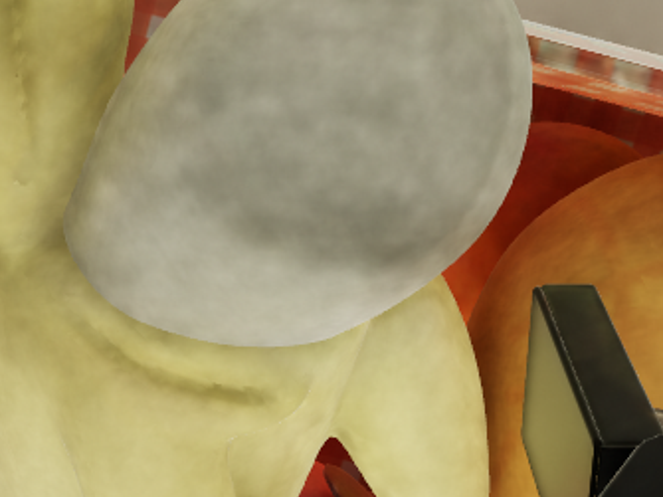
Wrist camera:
Give the depth of the banana plush toy near (284,113) relative to the camera.
Answer:
16.7 cm.
How much distance separates the camera from the spot at (610,236)?
Answer:
22.0 cm.
Estimate how far from the lens the spot at (62,30) is.
Answer:
17.8 cm.
Is the spot at (240,446) less than 10 cm out from the lens? Write 1 for yes and 0 for no.
Answer:
0
If I drew a straight line from the banana plush toy near (284,113) to the spot at (345,157), how long would it be?
Answer:
0.8 cm.
What distance is the spot at (232,26) from the camera at?
Answer:
16.9 cm.
How far into the scene is the spot at (303,32), counting from the camera?
Answer:
16.6 cm.
